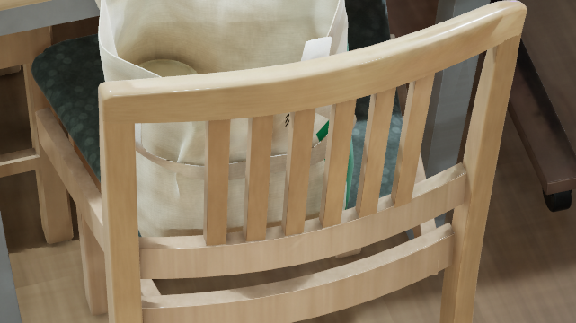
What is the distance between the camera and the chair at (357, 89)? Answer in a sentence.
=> The distance between the camera and the chair at (357, 89) comes out to 2.29 metres.
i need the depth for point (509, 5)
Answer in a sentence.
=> The range from the camera to point (509, 5) is 2.33 metres.
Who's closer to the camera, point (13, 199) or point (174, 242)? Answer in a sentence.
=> Of point (13, 199) and point (174, 242), the shallower in depth is point (174, 242).
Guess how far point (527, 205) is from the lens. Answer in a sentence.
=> The camera is separated from point (527, 205) by 3.28 metres.
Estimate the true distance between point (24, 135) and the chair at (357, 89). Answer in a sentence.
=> Measured in 3D, the distance from point (24, 135) to the chair at (357, 89) is 1.18 metres.
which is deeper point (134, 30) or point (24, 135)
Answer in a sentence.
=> Of point (134, 30) and point (24, 135), the one with the larger depth is point (24, 135).
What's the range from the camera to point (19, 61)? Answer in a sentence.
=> The scene depth at point (19, 61) is 2.94 metres.
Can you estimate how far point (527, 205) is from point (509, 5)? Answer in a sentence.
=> Point (527, 205) lies at a distance from point (509, 5) of about 0.99 metres.
